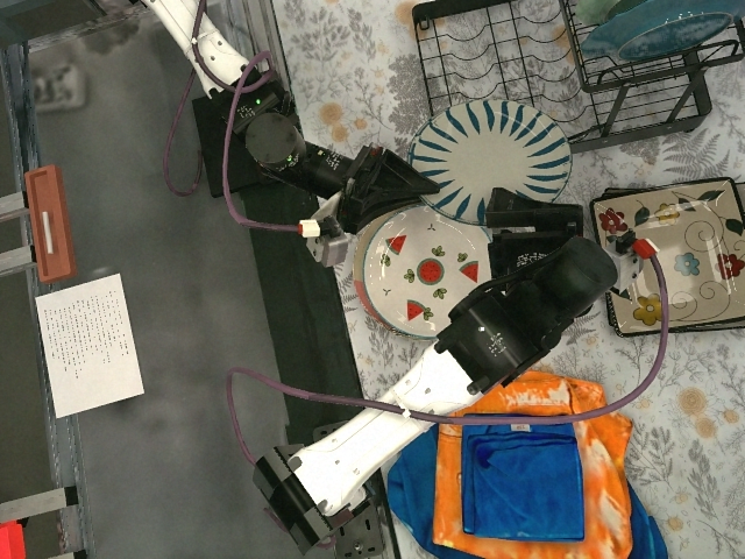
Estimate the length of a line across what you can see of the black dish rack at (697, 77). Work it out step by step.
True size ~ 43.3 cm
Opposite edges: (423, 76), (704, 76)
Size in the image = 704 - 423 = 281 px
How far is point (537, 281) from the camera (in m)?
0.671
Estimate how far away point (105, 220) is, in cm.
127.3
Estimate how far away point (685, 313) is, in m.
1.055
